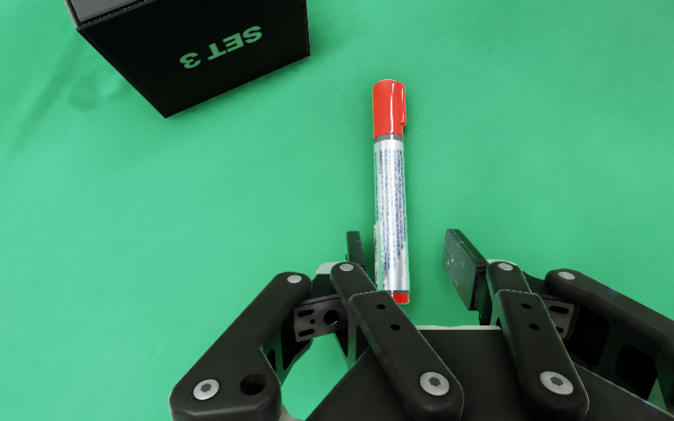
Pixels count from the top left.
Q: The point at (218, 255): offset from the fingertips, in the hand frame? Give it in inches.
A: Left: 3.9 inches, then down: 0.6 inches, then forward: 0.8 inches
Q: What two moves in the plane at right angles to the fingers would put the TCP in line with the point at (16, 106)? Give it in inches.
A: Left: 8.9 inches, then up: 2.5 inches
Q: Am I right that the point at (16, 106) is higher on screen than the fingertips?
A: Yes
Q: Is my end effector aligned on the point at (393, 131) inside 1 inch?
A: No
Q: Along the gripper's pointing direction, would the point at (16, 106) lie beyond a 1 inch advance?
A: Yes
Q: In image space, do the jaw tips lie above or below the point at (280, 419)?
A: Above
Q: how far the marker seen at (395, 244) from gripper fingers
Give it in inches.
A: Roughly 0.4 inches
